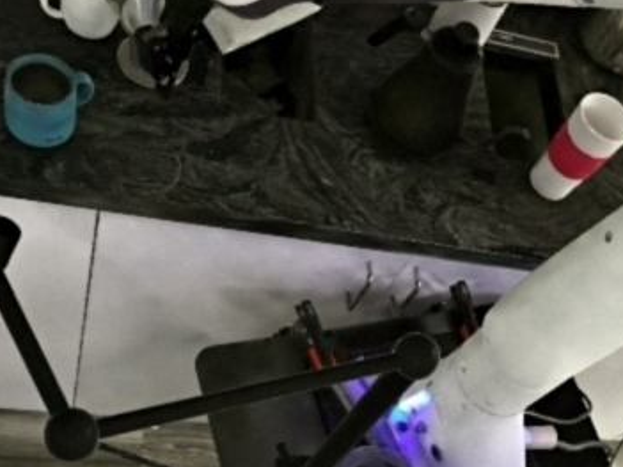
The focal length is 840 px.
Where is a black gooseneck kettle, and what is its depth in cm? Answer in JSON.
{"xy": [426, 125], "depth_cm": 122.0}
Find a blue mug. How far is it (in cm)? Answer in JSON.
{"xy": [38, 82], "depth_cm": 106.8}
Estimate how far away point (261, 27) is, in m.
0.802
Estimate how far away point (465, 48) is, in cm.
115.9
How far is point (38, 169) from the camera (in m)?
1.064
